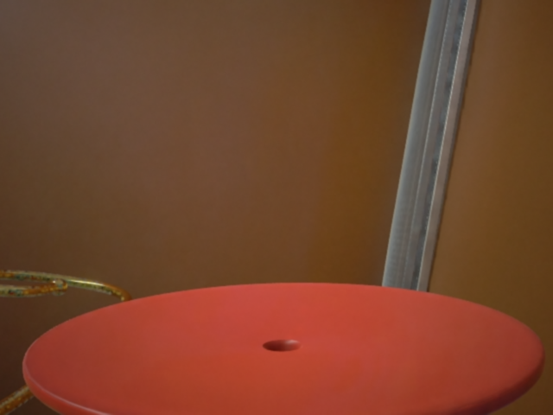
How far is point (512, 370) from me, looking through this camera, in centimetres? About 6.8 cm.
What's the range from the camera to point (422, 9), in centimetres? The depth is 67.9 cm.
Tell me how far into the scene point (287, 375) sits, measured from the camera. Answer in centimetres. 7.3 cm, roughly.
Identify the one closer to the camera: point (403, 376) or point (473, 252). Point (403, 376) is closer.
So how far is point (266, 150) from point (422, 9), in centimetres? I get 25.3 cm.
